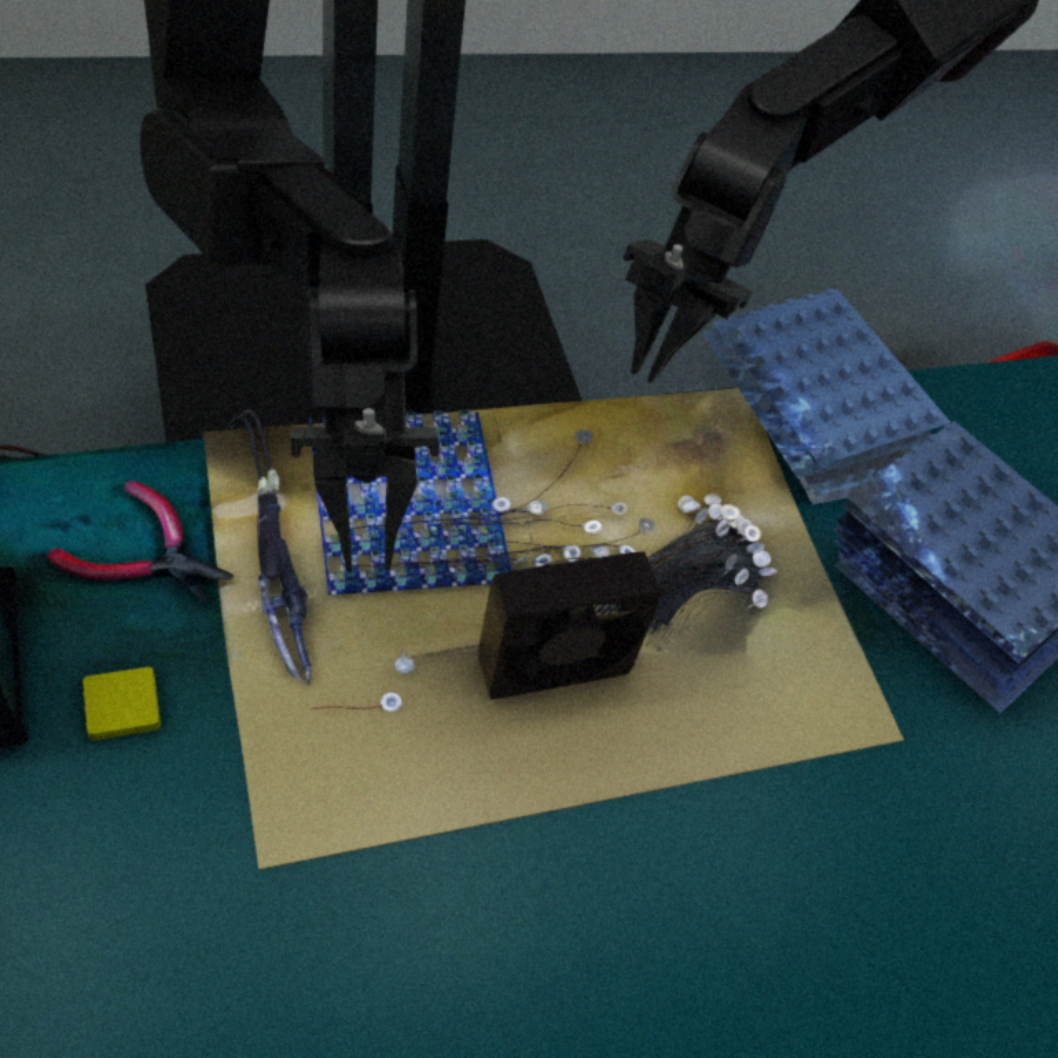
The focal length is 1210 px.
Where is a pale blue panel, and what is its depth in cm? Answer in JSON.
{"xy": [783, 344], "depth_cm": 117.1}
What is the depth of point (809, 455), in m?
1.104
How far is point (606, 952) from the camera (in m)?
0.857
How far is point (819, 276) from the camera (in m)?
2.495
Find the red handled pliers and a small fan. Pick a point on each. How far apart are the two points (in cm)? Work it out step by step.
Red handled pliers: pixel (171, 528), depth ≈ 98.2 cm
Small fan: pixel (535, 628), depth ≈ 90.6 cm
Gap in the image plane ≈ 30.8 cm
Depth gap = 98.2 − 90.6 = 7.6 cm
Straight-line distance = √(gap in the image plane² + depth gap²) = √(30.8² + 7.6²) = 31.7 cm
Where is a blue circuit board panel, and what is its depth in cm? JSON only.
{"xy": [439, 572], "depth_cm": 100.9}
